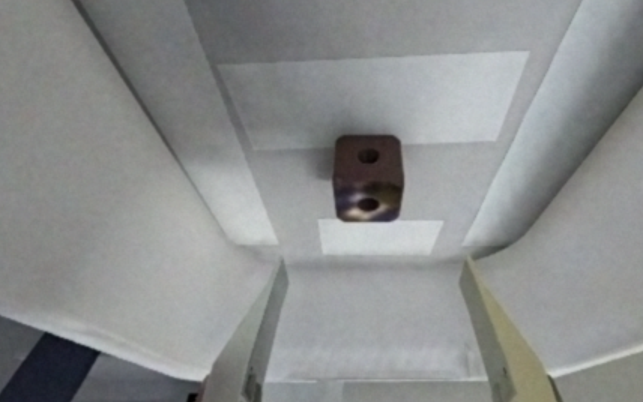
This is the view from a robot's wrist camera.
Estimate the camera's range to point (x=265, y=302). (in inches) 4.8 in
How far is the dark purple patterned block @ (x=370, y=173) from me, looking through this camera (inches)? 6.2 in
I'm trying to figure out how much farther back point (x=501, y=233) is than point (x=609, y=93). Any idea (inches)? 3.8 in
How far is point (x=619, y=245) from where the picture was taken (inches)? 5.8 in
